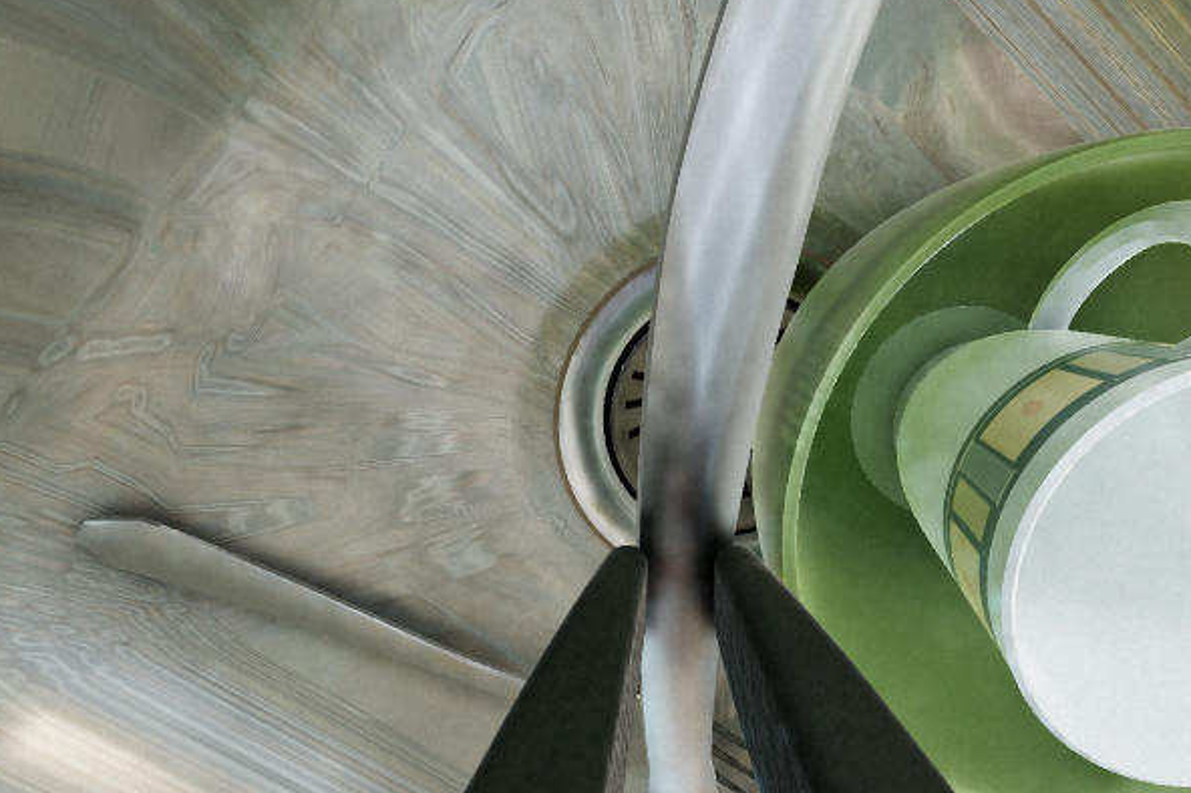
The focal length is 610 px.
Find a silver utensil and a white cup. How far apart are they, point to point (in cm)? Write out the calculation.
Silver utensil: at (238, 586), depth ≈ 17.3 cm
White cup: at (1147, 550), depth ≈ 16.1 cm
Gap in the image plane ≈ 24.6 cm
Depth gap = 17.3 - 16.1 = 1.2 cm
Straight-line distance = sqrt(gap in the image plane^2 + depth gap^2) = sqrt(24.6^2 + 1.2^2) = 24.6 cm
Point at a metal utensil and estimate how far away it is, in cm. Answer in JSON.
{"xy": [737, 260], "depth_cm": 7.4}
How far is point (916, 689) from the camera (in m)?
0.16
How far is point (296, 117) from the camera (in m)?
0.16
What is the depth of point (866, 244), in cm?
13.8
